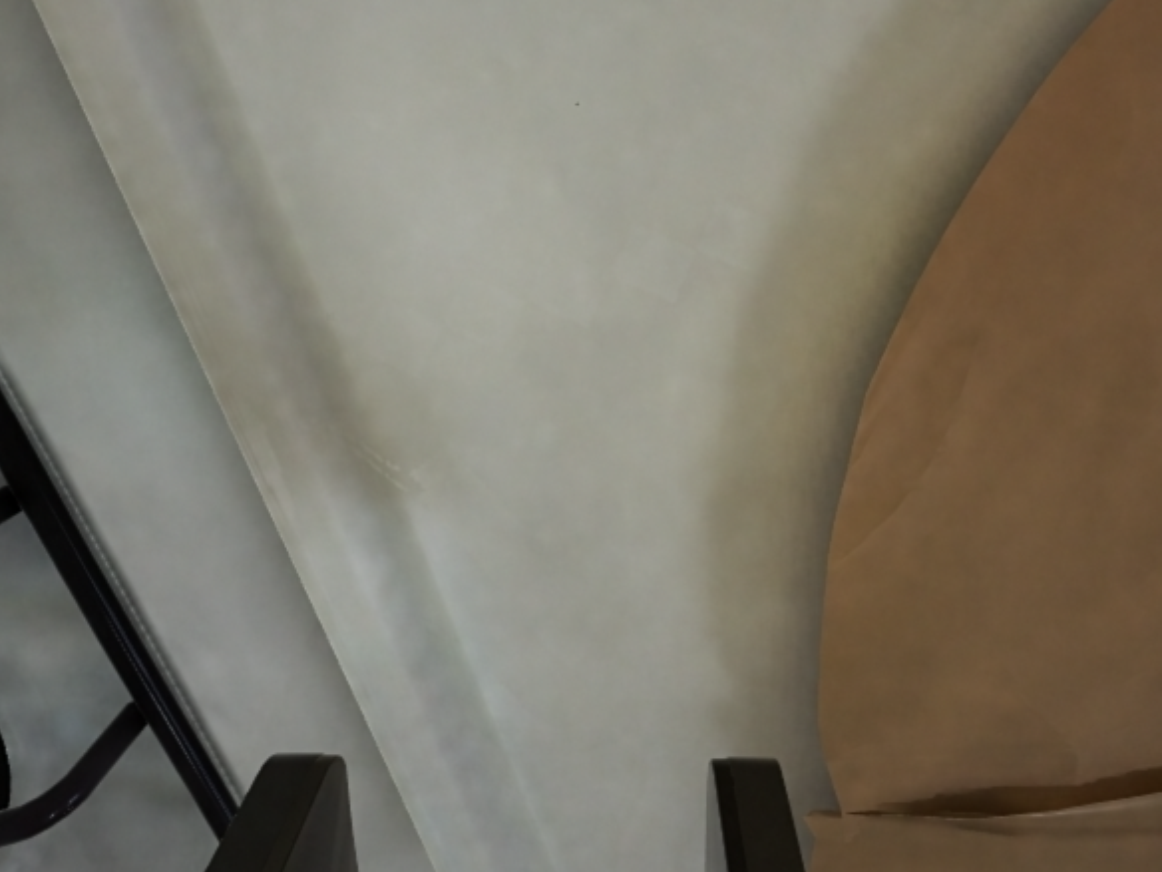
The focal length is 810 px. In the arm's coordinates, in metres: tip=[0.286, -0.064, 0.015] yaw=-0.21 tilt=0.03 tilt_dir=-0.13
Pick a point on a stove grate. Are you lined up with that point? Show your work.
Stove grate: at (56, 528)
Going straight down, the gripper lands at: (557, 564)
Offset right in the picture ≈ -0.107 m
Offset up in the picture ≈ -0.016 m, ignoring height (the point only appears above the landing spot because of the viewpoint)
Picture right, in the arm's axes = (cos(yaw), sin(yaw)) = (cos(-0.21), sin(-0.21)) = (0.978, -0.208)
Picture up, in the arm's axes = (-sin(yaw), cos(yaw)) = (0.208, 0.978)
Move = offset right × picture right + offset up × picture up = -0.107 × (0.978, -0.208) + (-0.016) × (0.208, 0.978) = (-0.108, 0.007) m
Target = tip + move = (0.286, -0.064) + (-0.108, 0.007) = (0.178, -0.057) m
Distance to move = √((-0.108)² + 0.007²) = 0.108 m
Lined up (within 0.02 m)? 0.108 ≥ 0.02, so no
